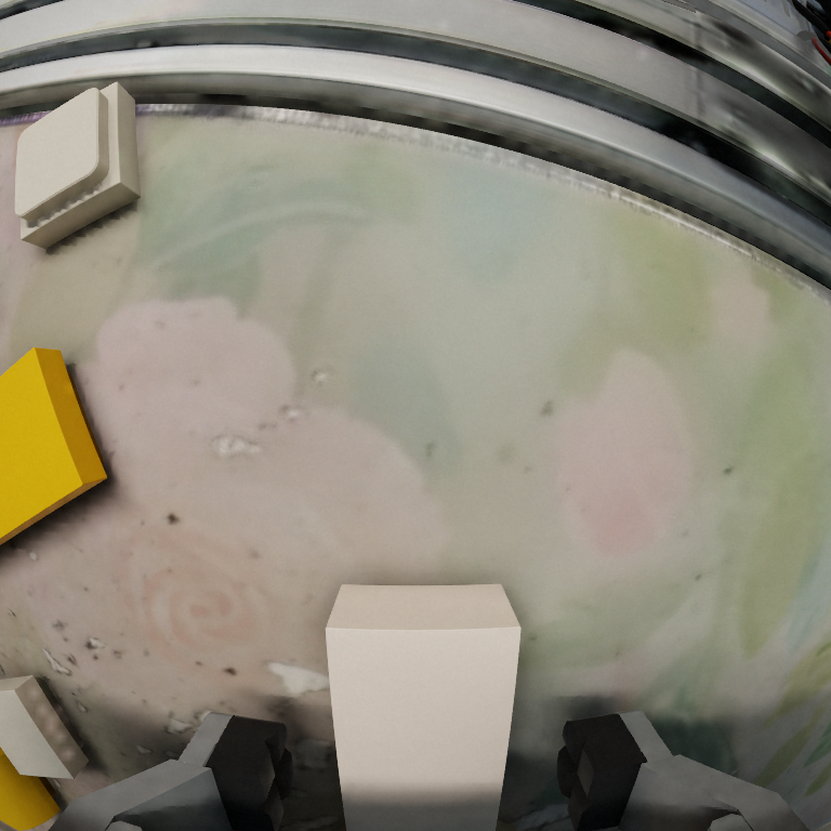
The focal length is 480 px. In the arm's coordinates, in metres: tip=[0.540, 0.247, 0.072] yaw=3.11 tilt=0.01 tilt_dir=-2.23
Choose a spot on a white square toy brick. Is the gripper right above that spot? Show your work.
White square toy brick: at (91, 142)
Going straight down, the gripper lands at: (424, 709)
Offset right in the image ≈ -0.072 m
Offset up in the image ≈ 0.123 m
Image right, in the arm's axes = (cos(yaw), sin(yaw)) = (cos(3.11), sin(3.11)) = (-1.000, 0.032)
Image up, in the arm's axes = (-sin(yaw), cos(yaw)) = (-0.032, -1.000)
Move = offset right × image right + offset up × image up = -0.072 × (-1.000, 0.032) + 0.123 × (-0.032, -1.000) = (0.068, -0.125) m
Target = tip + move = (0.540, 0.247) + (0.068, -0.125) = (0.608, 0.122) m
Distance to move = √(0.068² + (-0.125)²) = 0.142 m
Lined up (within 0.02 m)? 0.142 ≥ 0.02, so no
